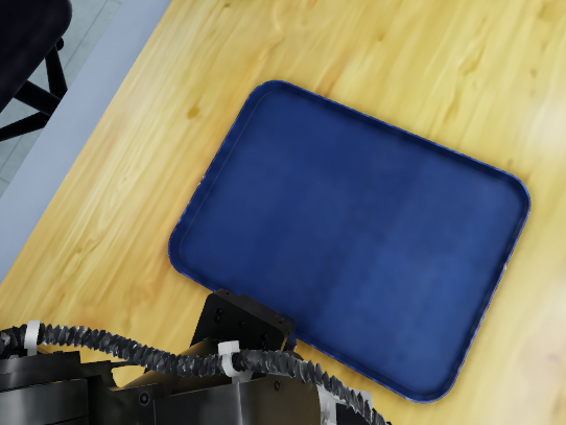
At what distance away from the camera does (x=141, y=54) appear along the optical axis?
618 mm

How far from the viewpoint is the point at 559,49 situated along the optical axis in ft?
1.519

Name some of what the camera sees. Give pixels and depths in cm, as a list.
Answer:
- dark blue plastic tray [335,259]: 49.2 cm

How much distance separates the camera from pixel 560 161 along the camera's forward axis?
44.3 cm

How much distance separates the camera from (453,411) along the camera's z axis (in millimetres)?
433

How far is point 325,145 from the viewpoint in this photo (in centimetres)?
51.9

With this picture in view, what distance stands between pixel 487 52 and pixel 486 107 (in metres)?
0.058

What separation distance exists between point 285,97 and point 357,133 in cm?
8.8

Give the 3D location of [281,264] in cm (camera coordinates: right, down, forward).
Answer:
(0.1, 4.9, 50.9)

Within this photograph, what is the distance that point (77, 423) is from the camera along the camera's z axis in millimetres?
258

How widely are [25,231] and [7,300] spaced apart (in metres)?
0.072

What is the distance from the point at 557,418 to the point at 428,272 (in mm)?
156

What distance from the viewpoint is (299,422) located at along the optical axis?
0.907ft

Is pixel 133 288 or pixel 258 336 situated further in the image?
pixel 133 288

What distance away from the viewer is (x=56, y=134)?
0.630m

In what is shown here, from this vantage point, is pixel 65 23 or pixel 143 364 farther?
pixel 65 23

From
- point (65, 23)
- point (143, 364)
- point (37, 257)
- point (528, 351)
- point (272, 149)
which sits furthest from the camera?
point (65, 23)

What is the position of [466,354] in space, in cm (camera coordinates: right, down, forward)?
(15.3, 11.8, 42.5)
